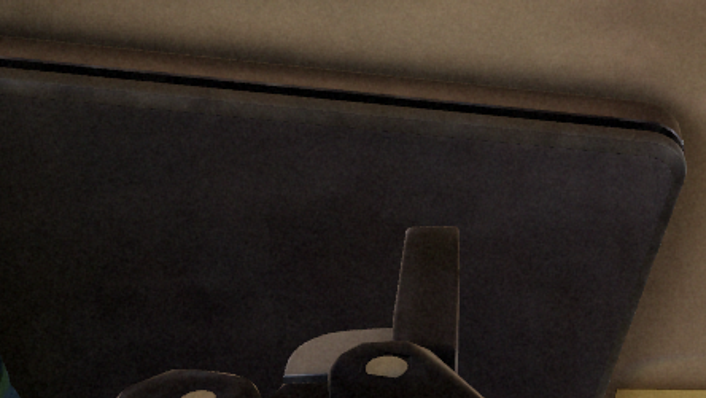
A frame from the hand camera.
Question: Compute the distance along the gripper's forward axis from the finger tips to the spot at x=676, y=110. [millimeters] Return JSON.
Answer: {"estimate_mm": 93}

